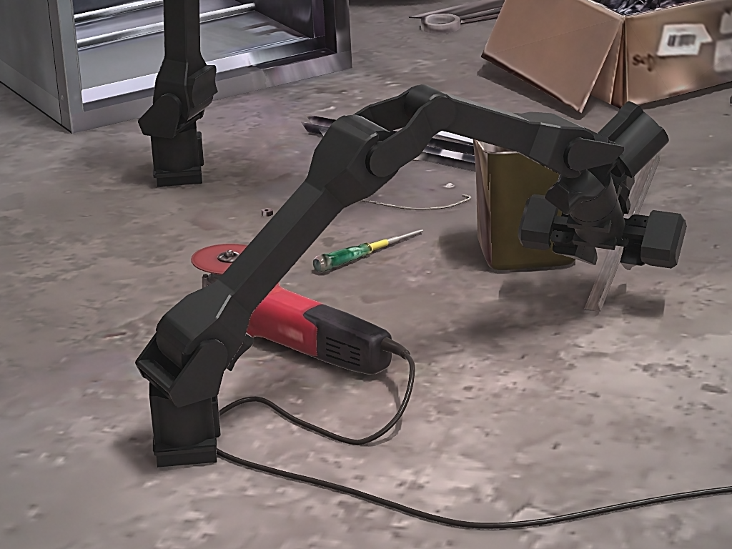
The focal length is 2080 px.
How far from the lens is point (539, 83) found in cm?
305.2

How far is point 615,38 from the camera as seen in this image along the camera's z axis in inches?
117.03

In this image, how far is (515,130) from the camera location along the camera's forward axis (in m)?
2.21

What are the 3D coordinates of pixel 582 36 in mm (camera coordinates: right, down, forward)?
(311, -342, 2993)

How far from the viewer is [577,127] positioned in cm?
223.6

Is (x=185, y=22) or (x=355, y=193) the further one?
(x=185, y=22)

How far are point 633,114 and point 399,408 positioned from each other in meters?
0.43

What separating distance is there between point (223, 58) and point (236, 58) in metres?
0.02

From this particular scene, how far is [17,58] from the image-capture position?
3.15 meters

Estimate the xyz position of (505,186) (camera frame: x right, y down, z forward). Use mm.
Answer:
(166, -104, 2470)

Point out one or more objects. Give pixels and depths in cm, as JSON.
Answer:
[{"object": "green yellow screwdriver", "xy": [359, 251], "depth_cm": 256.6}, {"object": "black cable", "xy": [326, 485], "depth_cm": 206.8}, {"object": "silver metal angle strip", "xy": [606, 275], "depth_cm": 249.4}]

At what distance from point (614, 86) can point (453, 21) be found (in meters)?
0.45

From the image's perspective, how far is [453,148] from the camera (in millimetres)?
2893

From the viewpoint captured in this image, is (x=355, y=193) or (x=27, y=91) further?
(x=27, y=91)

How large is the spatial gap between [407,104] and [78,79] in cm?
96.7

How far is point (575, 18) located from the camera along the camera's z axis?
9.884 ft

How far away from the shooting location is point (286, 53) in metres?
3.21

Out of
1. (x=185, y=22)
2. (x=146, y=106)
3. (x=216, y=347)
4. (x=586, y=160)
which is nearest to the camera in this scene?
(x=216, y=347)
